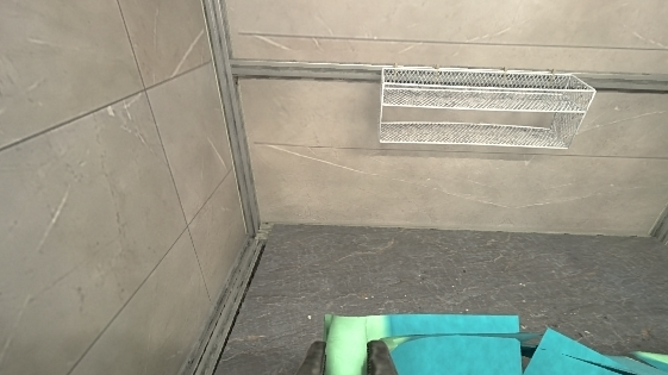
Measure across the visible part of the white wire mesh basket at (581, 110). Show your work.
Real size ≈ 43.1 cm
Edge pixels: (379, 102), (588, 109)
Size in the image = sqrt((588 - 379)^2 + (109 - 102)^2) = 209 px
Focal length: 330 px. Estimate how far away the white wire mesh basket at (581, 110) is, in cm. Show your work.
Distance = focal length * real size / size in the image = 330 * 43.1 / 209 = 68.1 cm
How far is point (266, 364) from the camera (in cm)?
58.8
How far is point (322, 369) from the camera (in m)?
0.080
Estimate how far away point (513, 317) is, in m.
0.161
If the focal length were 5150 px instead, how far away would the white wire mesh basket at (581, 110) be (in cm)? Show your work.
Distance = focal length * real size / size in the image = 5150 * 43.1 / 209 = 1062.0 cm
